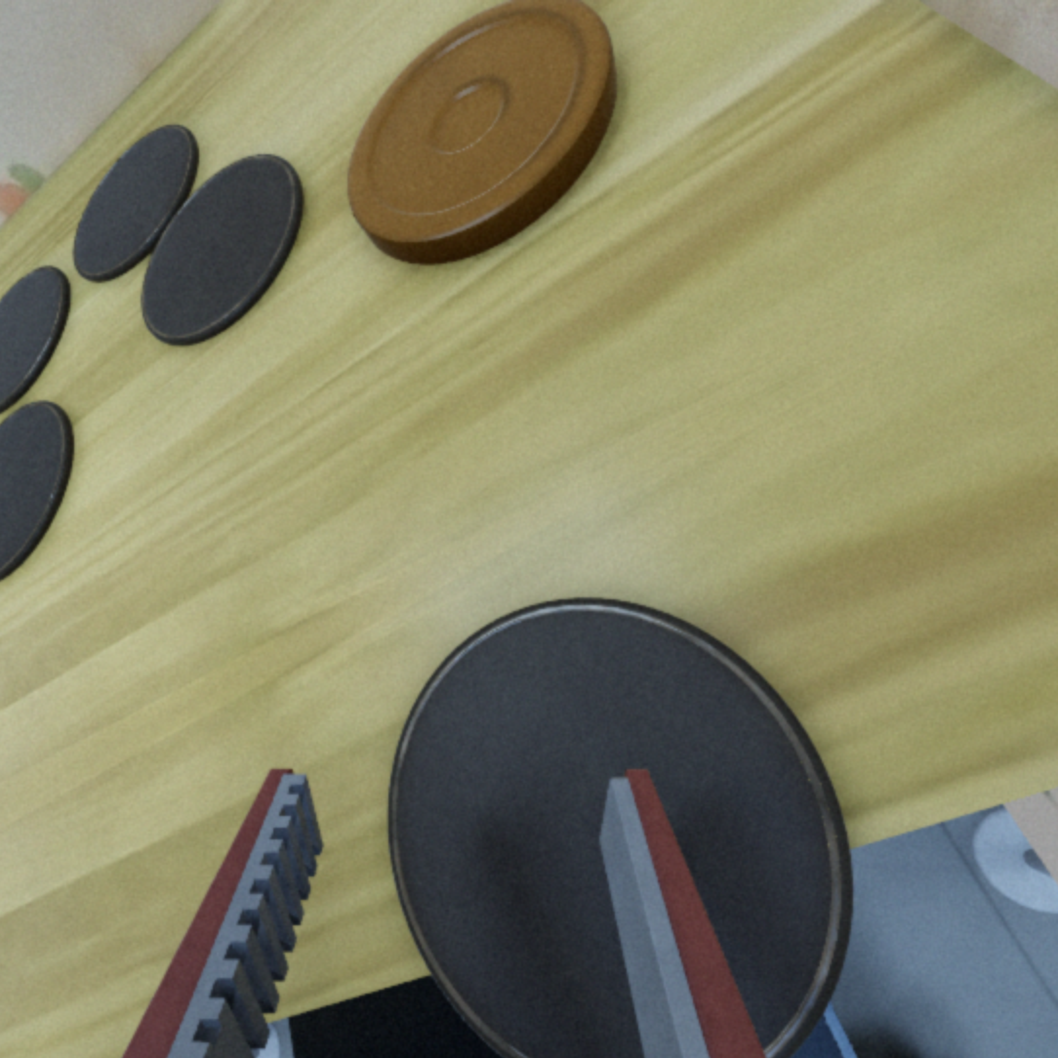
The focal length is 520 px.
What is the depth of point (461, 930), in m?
0.129
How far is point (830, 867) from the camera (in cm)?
10.7
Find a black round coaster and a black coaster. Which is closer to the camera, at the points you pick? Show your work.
Black round coaster: pixel (22, 455), depth ≈ 28.9 cm
Black coaster: pixel (198, 274), depth ≈ 26.1 cm
Compare the depths: 26.1 < 28.9
Closer to the camera: black coaster
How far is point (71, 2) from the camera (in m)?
0.330
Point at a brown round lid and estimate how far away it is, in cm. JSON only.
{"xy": [485, 88], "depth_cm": 19.9}
